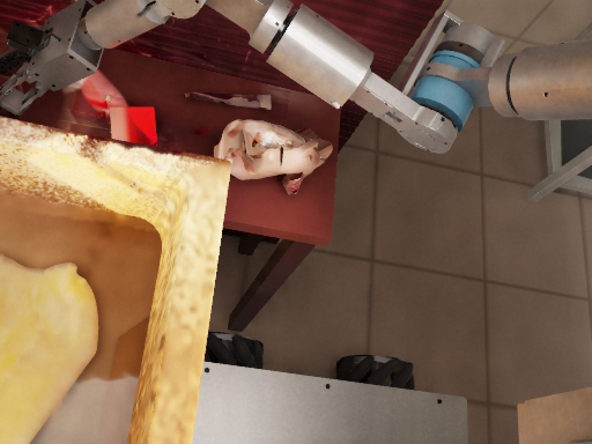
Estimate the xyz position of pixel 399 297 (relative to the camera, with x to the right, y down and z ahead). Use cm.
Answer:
(26.9, 19.7, 169.3)

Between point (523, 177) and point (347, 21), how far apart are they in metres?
1.236

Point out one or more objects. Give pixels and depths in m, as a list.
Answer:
- beige rag (280, 149): 0.900 m
- rusty sink basin (193, 226): 0.714 m
- thin flat strip (251, 98): 0.996 m

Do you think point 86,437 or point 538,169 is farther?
point 538,169

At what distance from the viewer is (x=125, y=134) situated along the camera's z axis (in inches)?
35.09

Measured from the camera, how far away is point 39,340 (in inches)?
28.11

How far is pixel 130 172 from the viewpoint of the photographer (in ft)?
2.427

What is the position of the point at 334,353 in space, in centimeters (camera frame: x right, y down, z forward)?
(9.5, 32.1, 159.2)

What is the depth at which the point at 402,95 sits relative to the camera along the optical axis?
705mm

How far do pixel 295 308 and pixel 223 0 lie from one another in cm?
103.1

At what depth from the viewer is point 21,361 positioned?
2.302 feet

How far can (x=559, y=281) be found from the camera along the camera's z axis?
6.042 ft

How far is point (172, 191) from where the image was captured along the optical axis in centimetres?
75.9

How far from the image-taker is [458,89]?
711 millimetres

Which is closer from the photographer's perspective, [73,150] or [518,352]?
[73,150]

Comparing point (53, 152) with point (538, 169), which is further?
point (538, 169)

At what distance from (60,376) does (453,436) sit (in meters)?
0.824

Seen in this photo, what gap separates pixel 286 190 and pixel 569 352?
1185 mm
